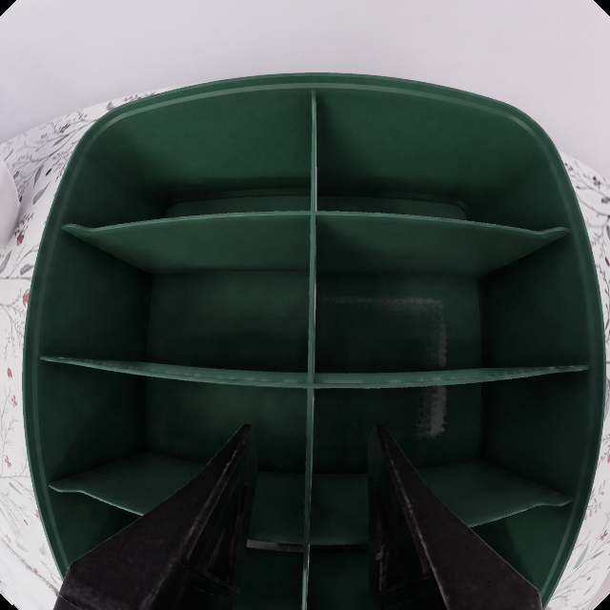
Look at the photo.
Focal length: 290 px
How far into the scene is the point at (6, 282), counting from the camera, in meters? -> It's 0.180 meters away.
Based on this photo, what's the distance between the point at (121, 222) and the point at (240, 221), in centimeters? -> The distance is about 9.0 centimeters.
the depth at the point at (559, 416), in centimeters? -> The depth is 8.6 centimeters.
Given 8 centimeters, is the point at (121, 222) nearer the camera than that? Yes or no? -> no
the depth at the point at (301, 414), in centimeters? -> About 14.9 centimeters from the camera.
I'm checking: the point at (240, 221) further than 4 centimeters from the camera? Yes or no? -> yes
